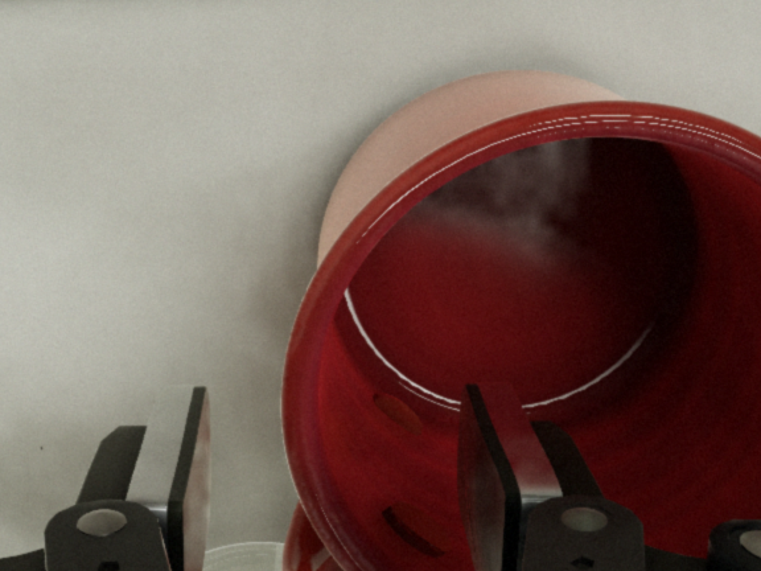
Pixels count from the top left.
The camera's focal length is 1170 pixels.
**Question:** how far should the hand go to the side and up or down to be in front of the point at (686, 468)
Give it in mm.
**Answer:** To line the gripper up with the point at (686, 468), it should move 66 millimeters to the right and 25 millimeters down.

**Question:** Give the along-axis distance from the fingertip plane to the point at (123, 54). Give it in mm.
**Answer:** The forward distance from the fingertips along the approach axis to the point at (123, 54) is 80 millimeters.

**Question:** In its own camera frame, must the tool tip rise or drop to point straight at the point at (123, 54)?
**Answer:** In the camera picture, the jaws need to travel toward the point at (123, 54) by going up.

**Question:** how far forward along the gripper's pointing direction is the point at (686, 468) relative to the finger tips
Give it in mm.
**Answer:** Moving straight along its axis, the tool tip reaches the level of the point at (686, 468) after 35 millimeters.

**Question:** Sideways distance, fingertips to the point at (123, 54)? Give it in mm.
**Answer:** The lateral offset of the point at (123, 54) from the gripper fingertips is 41 millimeters to the left.

